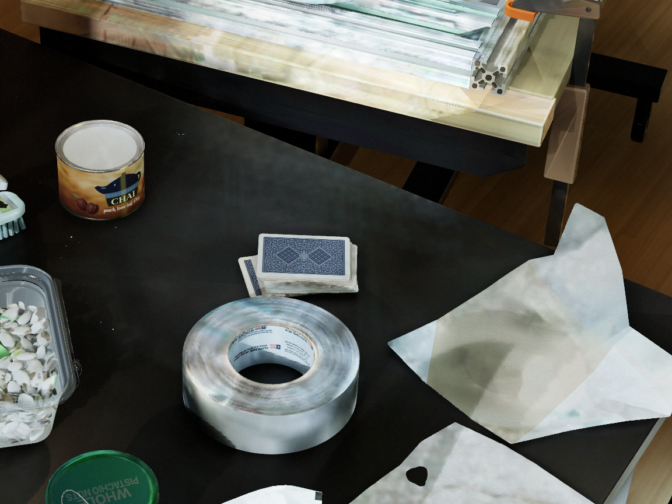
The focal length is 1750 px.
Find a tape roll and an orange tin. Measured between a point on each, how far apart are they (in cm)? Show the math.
Tape roll: at (210, 348), depth ≈ 152.4 cm
Orange tin: at (105, 189), depth ≈ 169.8 cm
Difference across the image ≈ 18.9 cm
Depth difference = 169.8 - 152.4 = 17.4 cm
Distance = sqrt(difference across the image^2 + depth difference^2) = sqrt(18.9^2 + 17.4^2) = 25.7 cm
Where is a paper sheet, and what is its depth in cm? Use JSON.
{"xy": [552, 318], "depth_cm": 165.2}
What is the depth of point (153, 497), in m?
1.362
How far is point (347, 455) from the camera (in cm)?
150.1
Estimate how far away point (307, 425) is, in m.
1.483
